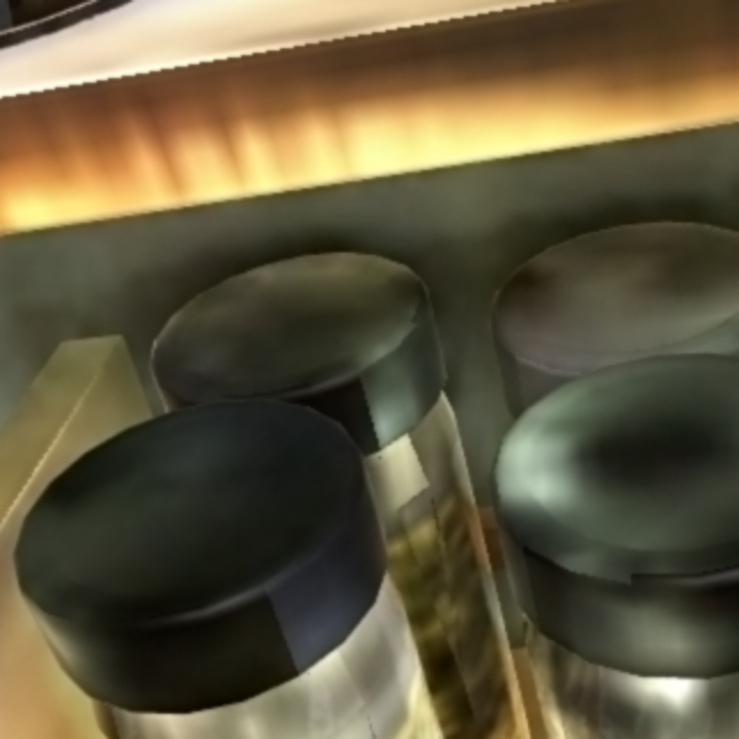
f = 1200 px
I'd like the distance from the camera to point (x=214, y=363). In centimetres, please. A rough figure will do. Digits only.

17

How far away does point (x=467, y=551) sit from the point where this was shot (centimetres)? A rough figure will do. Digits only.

18

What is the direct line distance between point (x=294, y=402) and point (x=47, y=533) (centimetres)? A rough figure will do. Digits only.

4

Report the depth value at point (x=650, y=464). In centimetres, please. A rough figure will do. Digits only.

12

